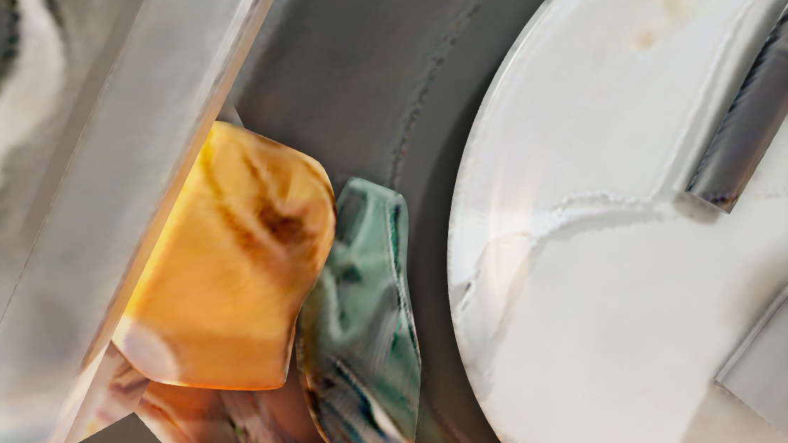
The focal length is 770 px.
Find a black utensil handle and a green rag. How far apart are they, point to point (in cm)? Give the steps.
Black utensil handle: at (738, 155), depth: about 27.5 cm
Green rag: at (372, 297), depth: about 28.6 cm
Offset in the image plane: about 14.0 cm
Depth offset = 28.6 - 27.5 = 1.1 cm
Total distance = sqrt(offset in the image plane^2 + depth offset^2) = sqrt(14.0^2 + 1.1^2) = 14.0 cm
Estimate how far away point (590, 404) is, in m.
0.300
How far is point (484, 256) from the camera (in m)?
0.276
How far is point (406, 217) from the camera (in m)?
0.291
